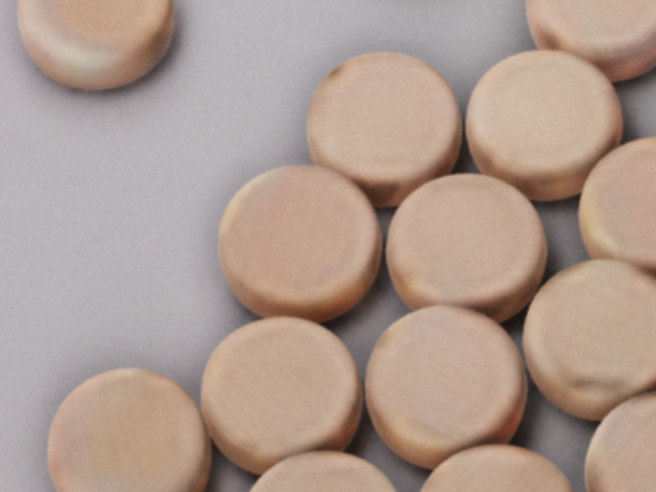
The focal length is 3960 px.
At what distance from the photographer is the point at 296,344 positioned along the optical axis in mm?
653

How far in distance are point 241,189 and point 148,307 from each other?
25mm

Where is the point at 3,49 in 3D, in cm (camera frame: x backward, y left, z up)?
(-69.5, 5.7, 3.4)

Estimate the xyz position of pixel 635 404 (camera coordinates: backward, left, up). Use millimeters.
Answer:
(-645, -50, -26)

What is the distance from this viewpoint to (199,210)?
2.223 feet

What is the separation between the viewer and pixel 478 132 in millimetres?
671

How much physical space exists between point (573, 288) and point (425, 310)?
0.081 ft

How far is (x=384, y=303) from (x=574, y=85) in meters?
0.050

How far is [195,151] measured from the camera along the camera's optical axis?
683 mm

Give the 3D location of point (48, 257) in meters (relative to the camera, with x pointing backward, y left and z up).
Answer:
(-0.674, 0.048, -0.002)

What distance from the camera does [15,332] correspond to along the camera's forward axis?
668 mm

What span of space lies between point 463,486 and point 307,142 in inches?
3.00

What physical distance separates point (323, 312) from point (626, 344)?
5.1 cm

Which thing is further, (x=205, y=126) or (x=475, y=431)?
(x=205, y=126)

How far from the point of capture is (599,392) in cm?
64.6

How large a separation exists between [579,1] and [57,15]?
0.090 meters

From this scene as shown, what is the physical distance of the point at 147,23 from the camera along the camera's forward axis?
2.244 ft

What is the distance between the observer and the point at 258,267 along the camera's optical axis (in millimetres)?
660

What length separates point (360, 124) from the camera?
2.206 ft
